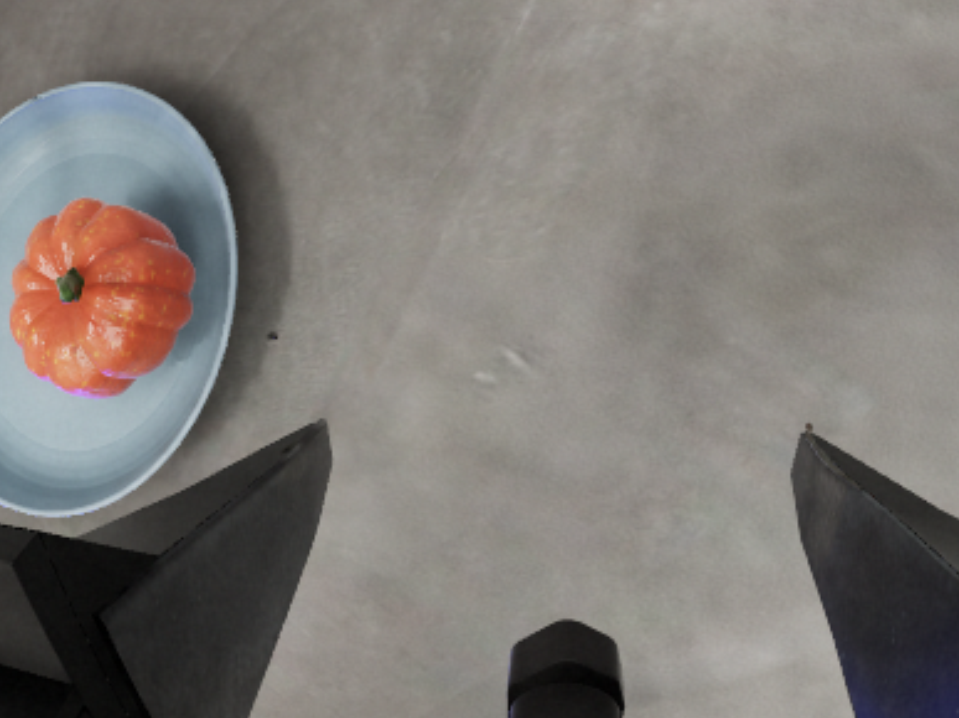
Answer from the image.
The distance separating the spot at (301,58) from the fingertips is 10 in.
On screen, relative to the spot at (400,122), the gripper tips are lower.
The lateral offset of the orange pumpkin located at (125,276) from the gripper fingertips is 6 in to the left.
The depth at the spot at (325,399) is 11 in.
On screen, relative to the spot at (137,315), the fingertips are lower.
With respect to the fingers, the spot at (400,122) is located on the left.
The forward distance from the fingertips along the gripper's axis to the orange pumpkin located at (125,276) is 4 in.
